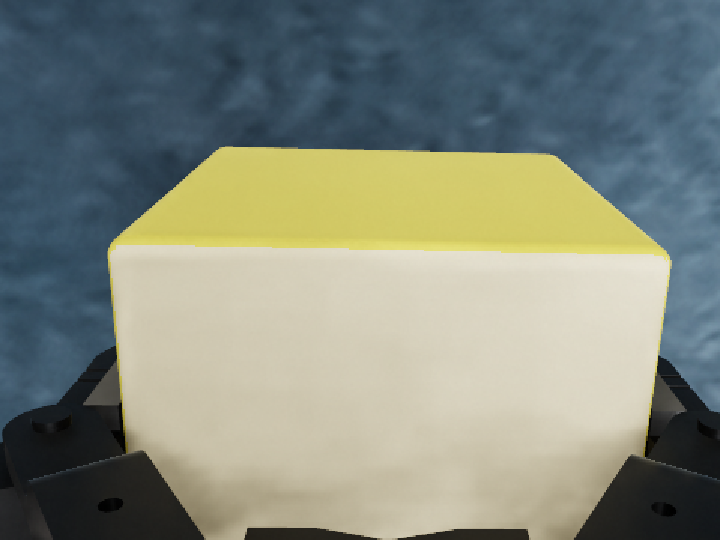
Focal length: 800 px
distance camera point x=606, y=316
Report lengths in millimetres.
~102 mm
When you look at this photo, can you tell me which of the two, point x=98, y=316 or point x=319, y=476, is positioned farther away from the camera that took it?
point x=98, y=316
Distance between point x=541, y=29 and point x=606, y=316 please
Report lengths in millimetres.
~109 mm
